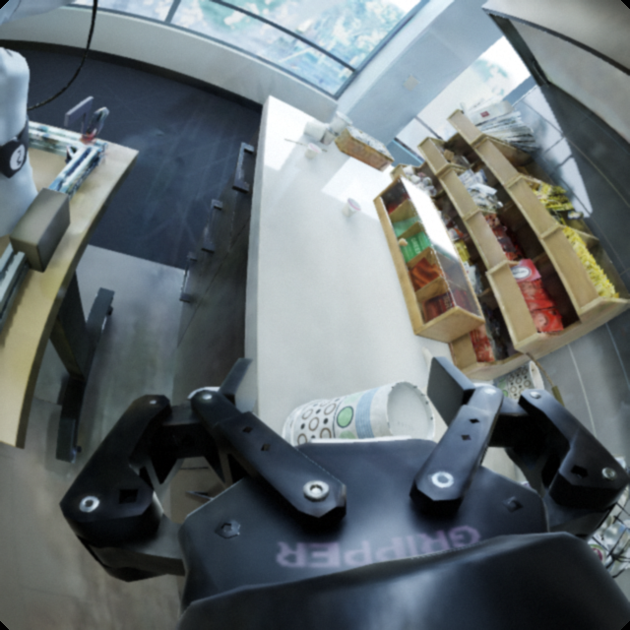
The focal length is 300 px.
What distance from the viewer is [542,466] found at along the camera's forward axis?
0.071m

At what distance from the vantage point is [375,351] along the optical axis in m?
0.429

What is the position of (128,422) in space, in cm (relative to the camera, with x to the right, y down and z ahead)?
(-5.7, 3.3, 7.6)

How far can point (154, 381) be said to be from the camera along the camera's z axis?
99.8 cm

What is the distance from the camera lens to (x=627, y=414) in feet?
1.133

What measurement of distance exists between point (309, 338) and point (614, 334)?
2.068 ft

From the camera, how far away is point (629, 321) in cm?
38.1

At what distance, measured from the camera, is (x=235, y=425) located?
7.3cm

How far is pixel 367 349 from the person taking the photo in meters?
0.421

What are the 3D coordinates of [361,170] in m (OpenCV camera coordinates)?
(0.127, -0.391, 0.751)

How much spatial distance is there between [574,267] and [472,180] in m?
0.363

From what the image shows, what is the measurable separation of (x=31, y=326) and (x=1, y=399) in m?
0.110

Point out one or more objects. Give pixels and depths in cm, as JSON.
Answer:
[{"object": "small wooden box", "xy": [377, 161], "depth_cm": 79.9}, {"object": "wooden tea box", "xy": [433, 317], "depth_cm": 48.1}, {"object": "red packet", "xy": [540, 324], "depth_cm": 42.3}, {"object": "drawer", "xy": [218, 249], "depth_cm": 73.5}]

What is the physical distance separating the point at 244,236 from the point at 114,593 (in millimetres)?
1173

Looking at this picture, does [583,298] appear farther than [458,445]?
Yes

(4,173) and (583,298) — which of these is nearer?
(4,173)

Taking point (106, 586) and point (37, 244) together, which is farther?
point (106, 586)

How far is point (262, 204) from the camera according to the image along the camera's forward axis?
441mm
